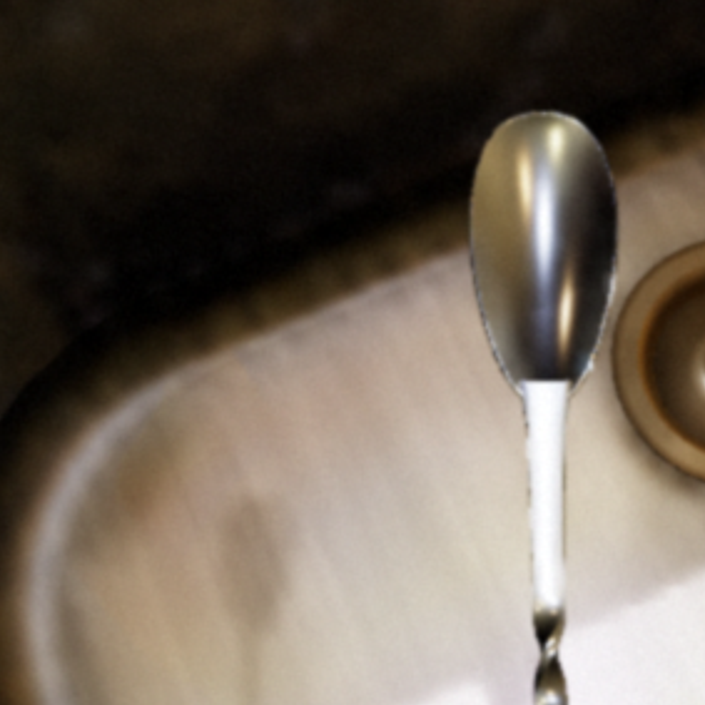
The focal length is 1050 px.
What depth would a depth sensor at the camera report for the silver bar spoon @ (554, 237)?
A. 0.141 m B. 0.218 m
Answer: A. 0.141 m
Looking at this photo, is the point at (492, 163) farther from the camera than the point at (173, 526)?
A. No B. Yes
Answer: A. No
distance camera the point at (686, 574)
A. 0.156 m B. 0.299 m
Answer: B. 0.299 m
